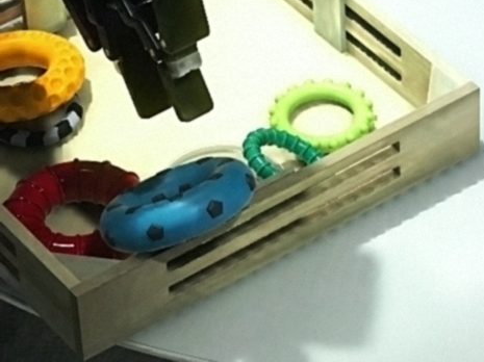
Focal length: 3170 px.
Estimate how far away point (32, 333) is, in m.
3.380
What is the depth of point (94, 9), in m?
1.816
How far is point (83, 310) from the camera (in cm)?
182.9
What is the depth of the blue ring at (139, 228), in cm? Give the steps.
Physical size ≈ 9.4 cm
Opposite edges: (99, 228), (254, 182)
Apparent size = √((254 − 99)² + (228 − 182)²) = 162 px
Depth = focal length × physical size / apparent size = 3170 × 9.4 / 162 = 183.9 cm
